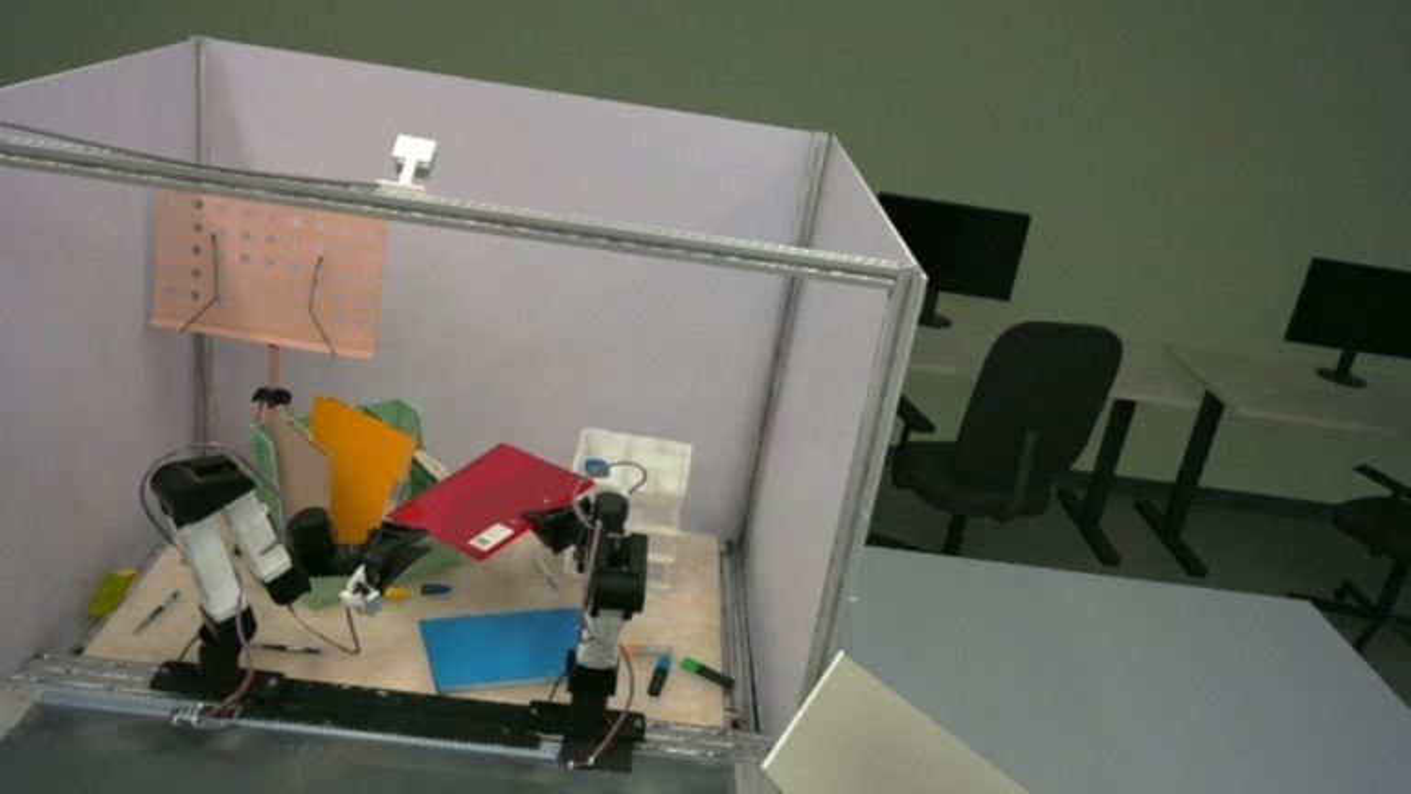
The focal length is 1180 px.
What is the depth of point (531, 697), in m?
2.069
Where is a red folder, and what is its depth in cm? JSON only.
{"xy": [478, 510], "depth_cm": 218.1}
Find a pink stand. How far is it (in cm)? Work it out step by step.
Location: (276, 317)
Opposite edges: (154, 300), (376, 322)
Span in pixels = √((376 - 154)² + (322 - 300)²) = 223 px
Real span ≈ 41.1 cm
Depth = focal length × real span / span in pixels = 1180 × 41.1 / 223 = 217.5 cm
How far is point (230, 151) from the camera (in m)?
2.422
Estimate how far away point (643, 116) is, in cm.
241.6
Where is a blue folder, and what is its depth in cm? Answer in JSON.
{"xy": [504, 655], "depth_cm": 214.9}
